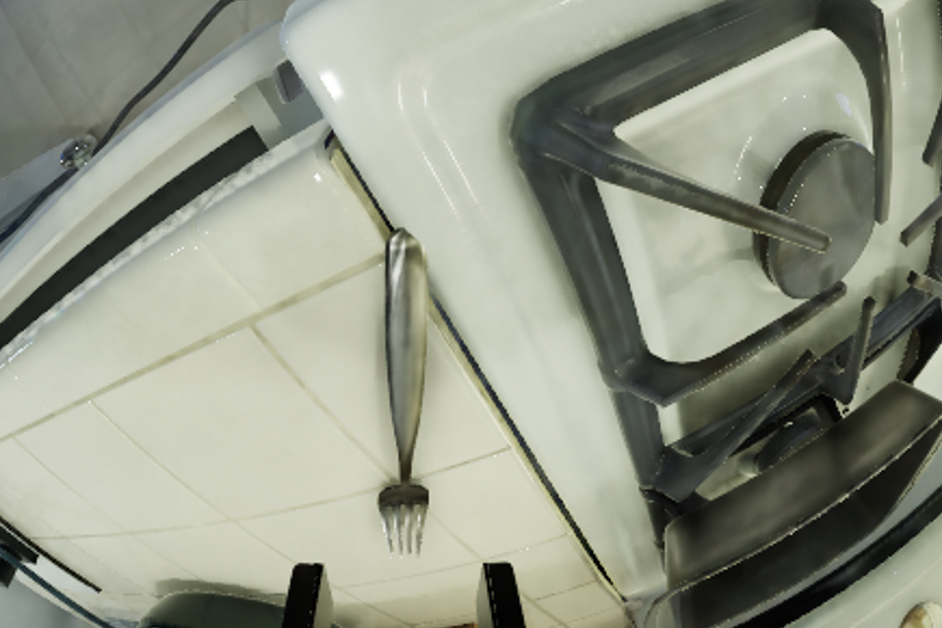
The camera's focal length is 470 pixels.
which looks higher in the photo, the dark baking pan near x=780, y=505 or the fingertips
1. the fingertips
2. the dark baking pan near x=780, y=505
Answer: 2
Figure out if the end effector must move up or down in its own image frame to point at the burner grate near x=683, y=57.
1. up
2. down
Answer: 1
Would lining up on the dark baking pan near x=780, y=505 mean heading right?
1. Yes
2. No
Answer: 1
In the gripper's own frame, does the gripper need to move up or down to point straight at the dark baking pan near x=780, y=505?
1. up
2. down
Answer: 2
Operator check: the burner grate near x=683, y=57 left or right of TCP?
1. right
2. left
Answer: 1
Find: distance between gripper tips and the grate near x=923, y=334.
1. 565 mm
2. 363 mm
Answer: 2
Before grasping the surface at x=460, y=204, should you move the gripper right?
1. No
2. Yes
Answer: 2
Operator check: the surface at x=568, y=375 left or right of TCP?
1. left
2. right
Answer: 2
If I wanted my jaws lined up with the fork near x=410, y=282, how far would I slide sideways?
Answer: 2 mm to the right.
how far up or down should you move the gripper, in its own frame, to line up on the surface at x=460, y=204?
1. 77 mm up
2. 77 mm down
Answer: 1
